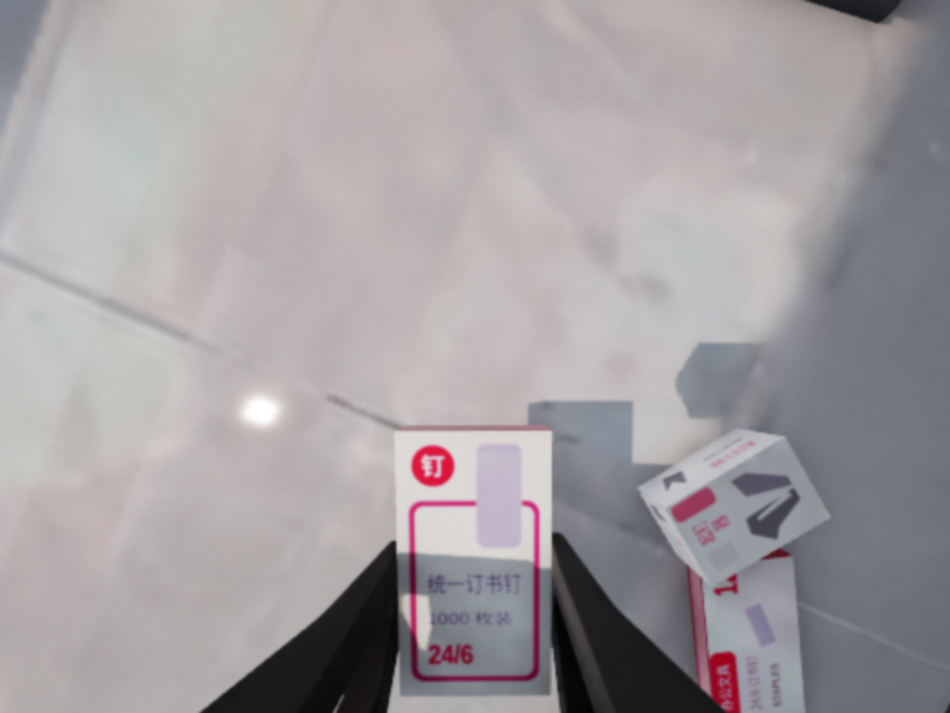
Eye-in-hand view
Quick question, how long is the staple box near (x=471, y=646)? Spell it out. -> seven centimetres
Would you mind estimating how wide the small white box near (x=750, y=496) is? Spell it out. -> six centimetres
the staple box near (x=471, y=646) broader than 9 centimetres
Return a boolean. -> false
